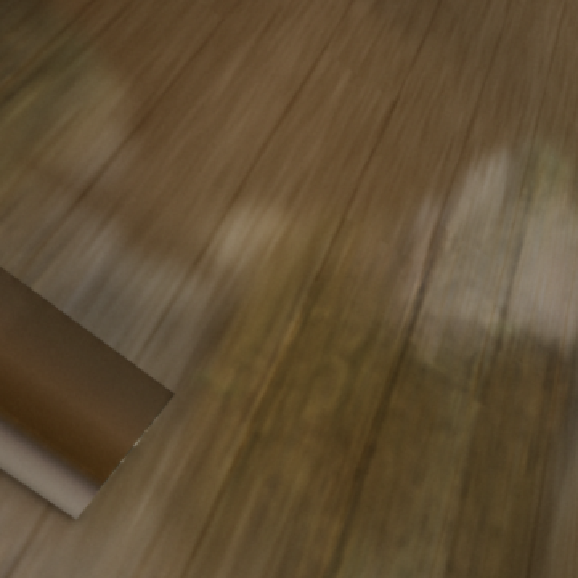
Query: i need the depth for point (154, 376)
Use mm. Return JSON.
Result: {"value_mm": 722}
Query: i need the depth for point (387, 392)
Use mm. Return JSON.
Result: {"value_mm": 829}
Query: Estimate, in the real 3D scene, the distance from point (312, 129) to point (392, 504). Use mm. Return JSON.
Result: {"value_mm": 536}
